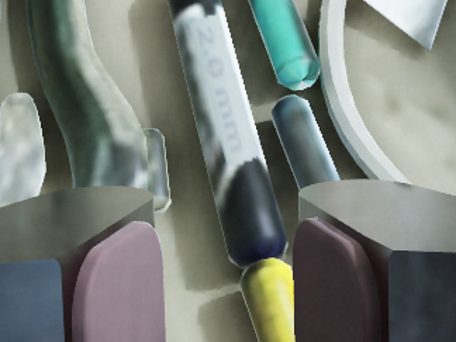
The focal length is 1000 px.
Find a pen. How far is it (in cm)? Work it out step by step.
Position in the image: (283, 47)
Edges: (259, 29), (299, 14)
Apparent span = √((299 − 259)² + (29 − 14)²) = 43 px
True span ≈ 1.3 cm
Distance = focal length × true span / apparent span = 1000 × 1.3 / 43 = 30.2 cm
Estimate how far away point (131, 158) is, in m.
0.287
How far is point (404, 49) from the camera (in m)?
0.318
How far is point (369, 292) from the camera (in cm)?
13.5
